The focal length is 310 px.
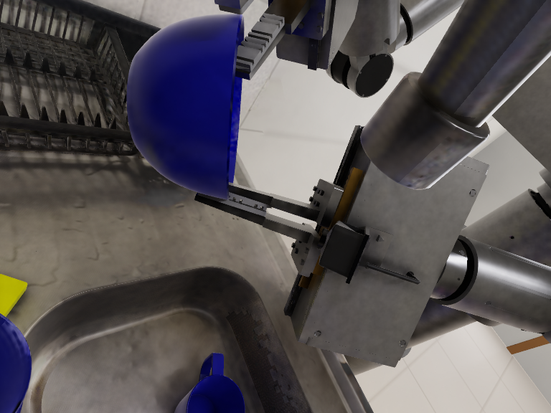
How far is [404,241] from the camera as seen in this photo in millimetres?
192

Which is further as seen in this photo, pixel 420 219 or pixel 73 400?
pixel 73 400

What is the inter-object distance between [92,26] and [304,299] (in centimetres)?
66.2

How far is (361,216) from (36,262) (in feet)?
1.266

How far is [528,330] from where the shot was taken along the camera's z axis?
0.226 m

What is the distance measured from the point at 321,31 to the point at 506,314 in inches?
8.87

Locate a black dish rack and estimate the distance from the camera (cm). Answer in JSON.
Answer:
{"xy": [129, 32], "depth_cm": 62.2}

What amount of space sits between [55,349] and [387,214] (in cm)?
46.2

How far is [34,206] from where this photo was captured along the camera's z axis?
404 millimetres

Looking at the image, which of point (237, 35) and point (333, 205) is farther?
point (333, 205)

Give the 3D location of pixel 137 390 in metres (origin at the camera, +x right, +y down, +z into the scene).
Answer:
(-0.195, 0.260, 0.436)

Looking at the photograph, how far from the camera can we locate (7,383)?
0.209 m

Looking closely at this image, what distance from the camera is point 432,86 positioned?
0.190ft

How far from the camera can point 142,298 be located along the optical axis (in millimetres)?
458

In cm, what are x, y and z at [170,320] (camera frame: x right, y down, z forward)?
(-17.6, 19.0, 51.7)

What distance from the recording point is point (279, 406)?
0.471 meters

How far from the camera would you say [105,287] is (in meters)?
0.390

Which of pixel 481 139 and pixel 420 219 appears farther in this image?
pixel 420 219
